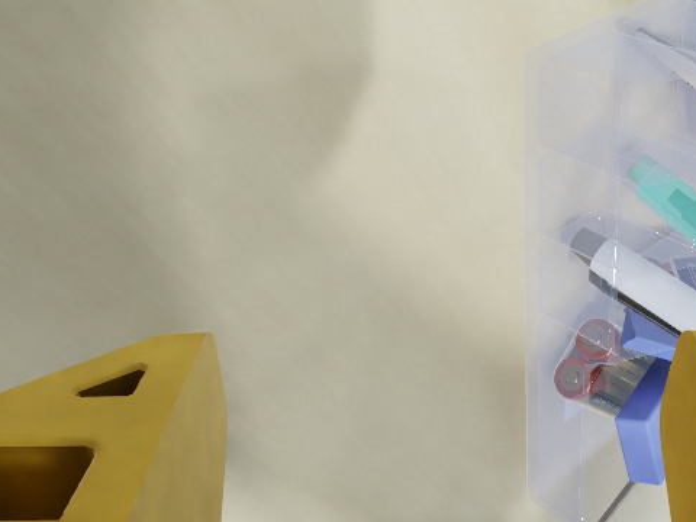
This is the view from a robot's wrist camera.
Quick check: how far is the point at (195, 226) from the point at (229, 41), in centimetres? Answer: 3.8 cm
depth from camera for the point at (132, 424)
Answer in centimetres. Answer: 6.8 cm
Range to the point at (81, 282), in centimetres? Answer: 17.8 cm
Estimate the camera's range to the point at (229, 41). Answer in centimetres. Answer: 17.7 cm
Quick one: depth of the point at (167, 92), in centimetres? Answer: 17.3 cm
